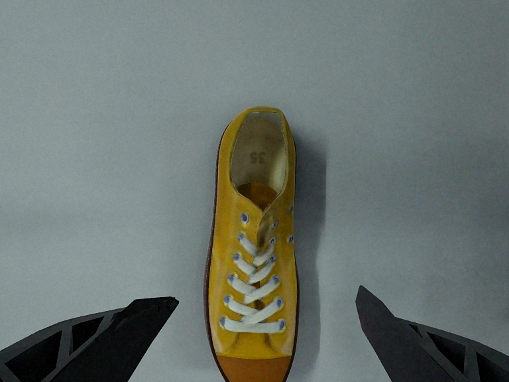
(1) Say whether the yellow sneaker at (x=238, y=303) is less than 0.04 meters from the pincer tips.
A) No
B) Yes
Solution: A
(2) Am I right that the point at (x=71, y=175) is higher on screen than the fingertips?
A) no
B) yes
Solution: B
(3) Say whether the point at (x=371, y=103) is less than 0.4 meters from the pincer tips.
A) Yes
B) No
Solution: A
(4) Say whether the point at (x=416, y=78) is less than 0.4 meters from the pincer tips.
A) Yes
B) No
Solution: A
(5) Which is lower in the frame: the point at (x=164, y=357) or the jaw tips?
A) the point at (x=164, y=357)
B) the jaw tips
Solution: A
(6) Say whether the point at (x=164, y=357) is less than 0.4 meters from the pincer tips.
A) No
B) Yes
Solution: B
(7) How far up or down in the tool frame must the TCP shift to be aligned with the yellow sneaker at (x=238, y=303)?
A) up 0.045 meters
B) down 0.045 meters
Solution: B
